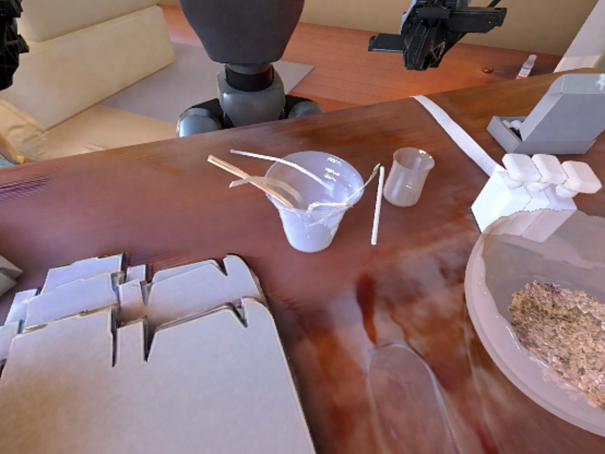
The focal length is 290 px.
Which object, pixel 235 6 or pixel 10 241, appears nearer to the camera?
pixel 10 241

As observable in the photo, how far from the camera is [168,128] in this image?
185.1cm

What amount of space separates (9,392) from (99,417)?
0.076 m

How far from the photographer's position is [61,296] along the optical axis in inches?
11.25

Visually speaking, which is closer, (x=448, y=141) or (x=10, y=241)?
(x=10, y=241)

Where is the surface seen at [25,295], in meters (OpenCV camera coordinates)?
(-0.284, 0.070, 0.294)

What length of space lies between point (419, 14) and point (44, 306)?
1.521 ft

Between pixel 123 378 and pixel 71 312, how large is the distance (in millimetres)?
105

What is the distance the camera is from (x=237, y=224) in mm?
369

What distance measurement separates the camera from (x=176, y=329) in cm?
24.8

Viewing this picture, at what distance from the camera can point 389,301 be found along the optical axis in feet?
1.001

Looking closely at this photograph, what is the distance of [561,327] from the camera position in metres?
0.280

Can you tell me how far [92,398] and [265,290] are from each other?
0.530 ft

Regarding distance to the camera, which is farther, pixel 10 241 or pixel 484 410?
pixel 10 241

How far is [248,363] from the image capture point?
232 millimetres

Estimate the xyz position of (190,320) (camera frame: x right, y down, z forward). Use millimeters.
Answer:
(-100, 83, 257)

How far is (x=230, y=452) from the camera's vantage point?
19.6 cm
